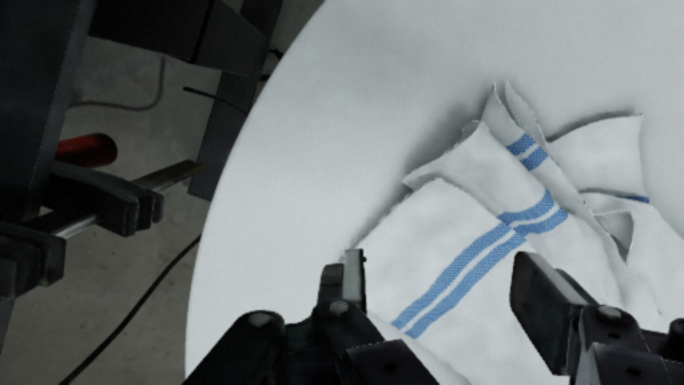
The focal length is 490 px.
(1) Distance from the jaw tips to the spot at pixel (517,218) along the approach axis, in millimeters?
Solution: 160 mm.
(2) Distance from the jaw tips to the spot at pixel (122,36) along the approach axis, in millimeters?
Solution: 241 mm.
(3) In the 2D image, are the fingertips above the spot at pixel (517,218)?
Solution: No.
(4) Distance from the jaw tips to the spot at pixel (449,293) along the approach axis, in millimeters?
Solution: 166 mm.
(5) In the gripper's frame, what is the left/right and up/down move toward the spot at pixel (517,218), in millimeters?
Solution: 86 mm to the right / 37 mm down.
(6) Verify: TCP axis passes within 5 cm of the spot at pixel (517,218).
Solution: No.
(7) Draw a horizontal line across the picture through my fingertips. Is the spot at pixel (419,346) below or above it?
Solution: Below.
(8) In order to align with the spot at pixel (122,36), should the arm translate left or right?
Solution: Left.
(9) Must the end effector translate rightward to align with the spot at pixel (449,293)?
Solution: Yes.
